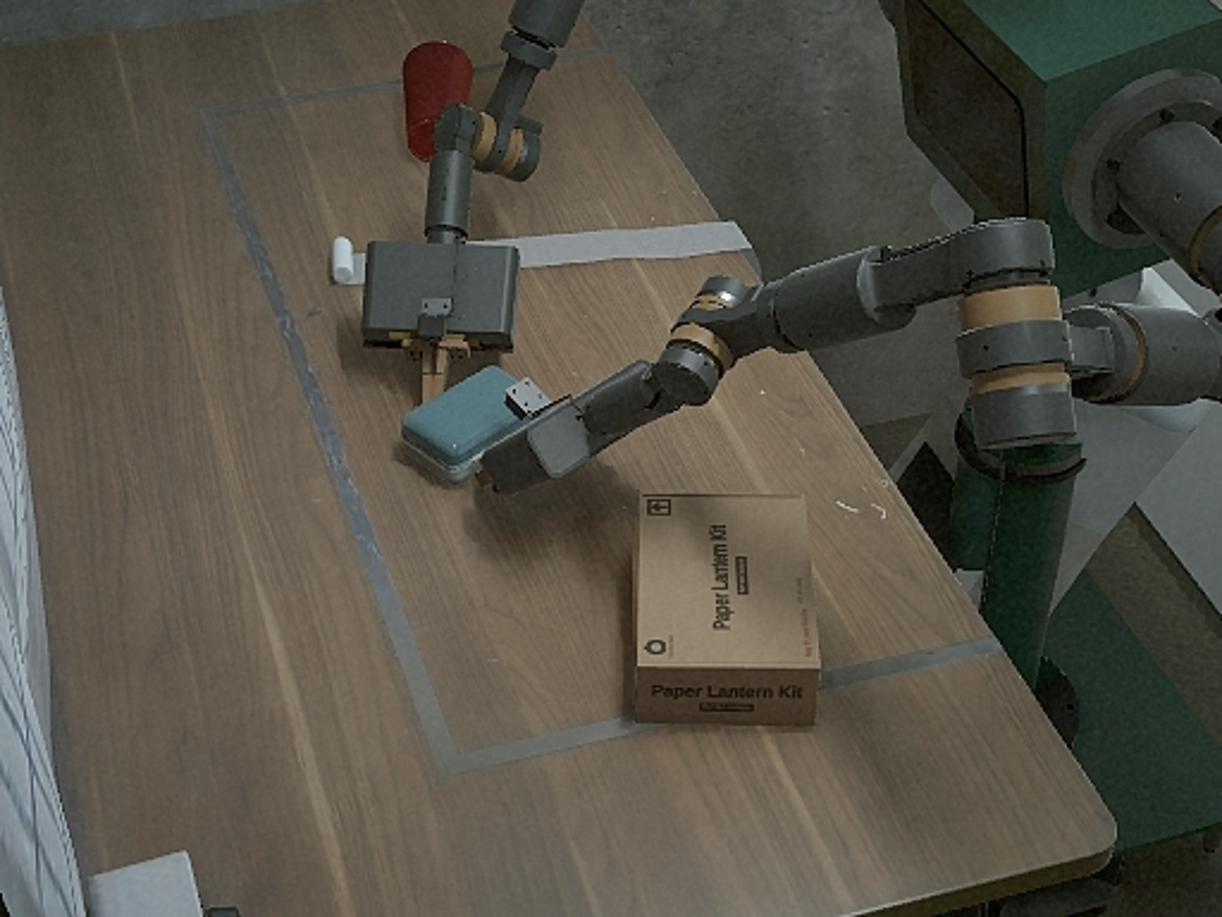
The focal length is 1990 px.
check: width of the brown cardboard package < 0.08 metres?
No.
When you look at this picture and think about how far things are from the camera, which would you say is nearer, the white bandage located at 559,249 or the brown cardboard package?
brown cardboard package
Straight-line distance, the white bandage located at 559,249 to the brown cardboard package located at 714,634 in m? Round it. Leave out the unit.
0.6
